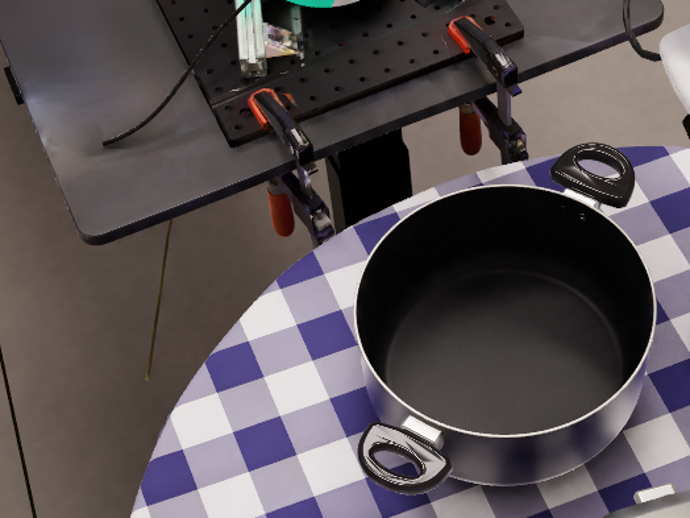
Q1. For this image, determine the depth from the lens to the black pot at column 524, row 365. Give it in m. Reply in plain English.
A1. I'd say 1.36 m.

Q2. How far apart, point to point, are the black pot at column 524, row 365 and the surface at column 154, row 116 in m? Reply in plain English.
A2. It comes to 0.41 m.

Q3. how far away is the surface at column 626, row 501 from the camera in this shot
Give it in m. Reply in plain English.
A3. Approximately 1.29 m.

